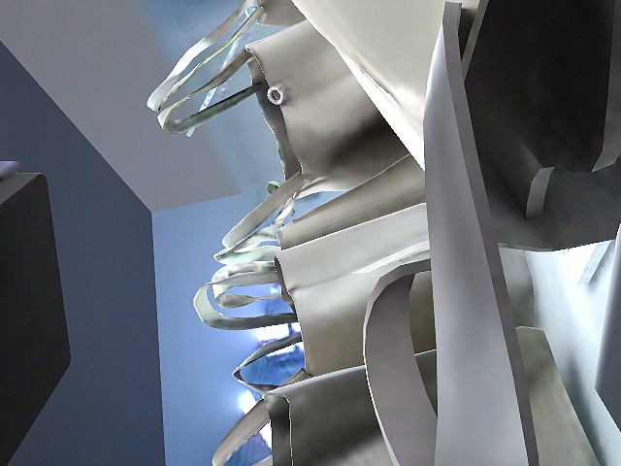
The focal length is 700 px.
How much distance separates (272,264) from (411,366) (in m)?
0.628

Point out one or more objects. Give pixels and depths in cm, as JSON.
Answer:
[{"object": "tote", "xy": [277, 8], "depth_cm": 96.5}]

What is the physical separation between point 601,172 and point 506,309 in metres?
0.204

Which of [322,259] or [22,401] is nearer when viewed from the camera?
[22,401]

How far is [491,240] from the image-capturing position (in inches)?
5.17

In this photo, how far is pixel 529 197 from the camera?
0.289 metres

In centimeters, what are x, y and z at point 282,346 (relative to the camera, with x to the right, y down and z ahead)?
(-3.9, 16.0, 99.4)

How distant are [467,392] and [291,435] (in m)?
0.423

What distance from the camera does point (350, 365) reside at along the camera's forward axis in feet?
2.330

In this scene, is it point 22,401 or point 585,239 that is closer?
point 22,401

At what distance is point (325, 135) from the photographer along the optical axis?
2.558 ft

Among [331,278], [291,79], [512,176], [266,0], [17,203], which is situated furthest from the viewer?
[266,0]

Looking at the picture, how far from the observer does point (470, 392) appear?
0.447 feet

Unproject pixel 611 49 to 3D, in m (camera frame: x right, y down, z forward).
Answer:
(0.078, -0.047, 0.182)

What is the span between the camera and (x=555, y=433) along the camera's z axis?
55.7 centimetres

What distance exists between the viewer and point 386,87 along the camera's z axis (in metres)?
0.227

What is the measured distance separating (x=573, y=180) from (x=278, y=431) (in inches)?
17.27

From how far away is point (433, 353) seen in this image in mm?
586
